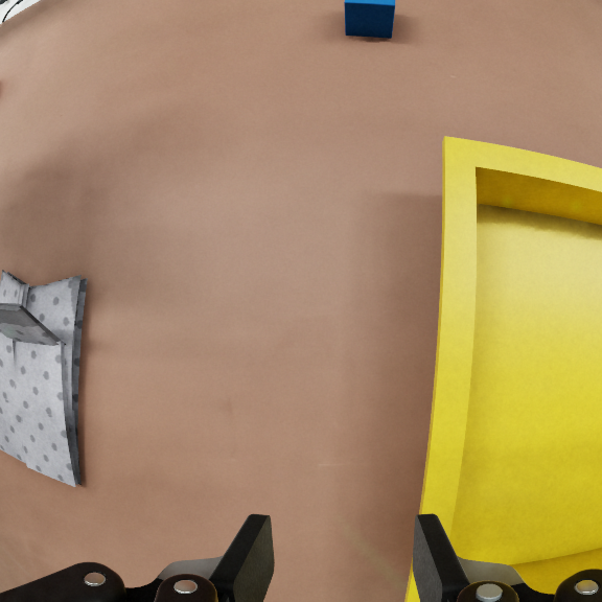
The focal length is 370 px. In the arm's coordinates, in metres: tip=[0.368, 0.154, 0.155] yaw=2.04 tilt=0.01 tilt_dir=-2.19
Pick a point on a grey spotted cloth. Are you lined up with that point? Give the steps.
Grey spotted cloth: at (45, 404)
Where the gripper would land: (351, 417)
Error right in the image ≈ -0.299 m
Error up in the image ≈ -0.010 m, ignoring height (the point only appears above the landing spot because of the viewpoint)
Image right, in the arm's axes = (cos(yaw), sin(yaw)) = (cos(2.04), sin(2.04)) = (-0.452, 0.892)
Image up, in the arm's axes = (-sin(yaw), cos(yaw)) = (-0.892, -0.452)
Move = error right * image right + error up * image up = -0.299 * (-0.452, 0.892) + (-0.010) * (-0.892, -0.452) = (0.144, -0.262) m
Target = tip + move = (0.368, 0.154) + (0.144, -0.262) = (0.512, -0.108) m
Length of the move = sqrt(0.144^2 + (-0.262)^2) = 0.299 m
Lined up (within 0.02 m)? 0.299 >= 0.02, so no
